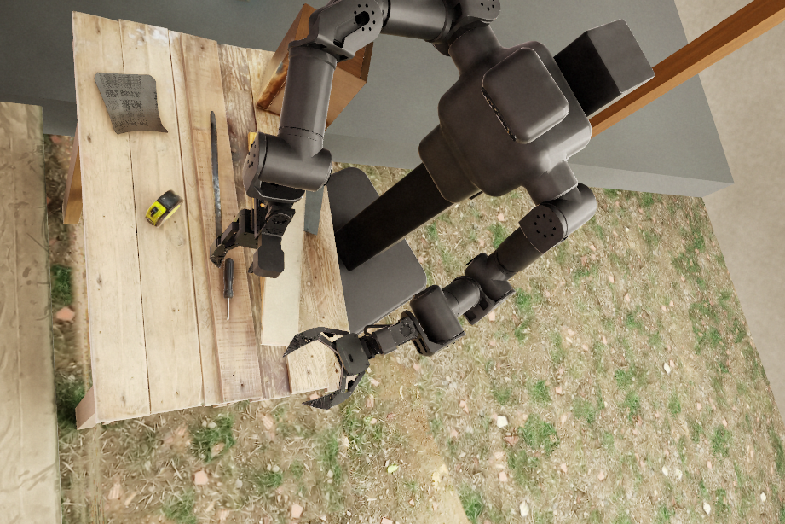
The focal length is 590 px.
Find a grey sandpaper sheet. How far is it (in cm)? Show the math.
Location: (139, 97)
Edge pixels: (106, 108), (156, 96)
Apparent span = sqrt((156 - 106)^2 + (108 - 96)^2) = 51 px
True span ≈ 11.4 cm
Distance = focal length * true span / apparent span = 590 * 11.4 / 51 = 131.9 cm
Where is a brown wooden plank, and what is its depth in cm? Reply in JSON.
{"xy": [234, 387], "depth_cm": 119.6}
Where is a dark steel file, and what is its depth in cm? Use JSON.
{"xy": [216, 211], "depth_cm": 128.1}
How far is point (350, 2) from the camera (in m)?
0.944
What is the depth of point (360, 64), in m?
1.346
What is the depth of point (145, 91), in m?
1.287
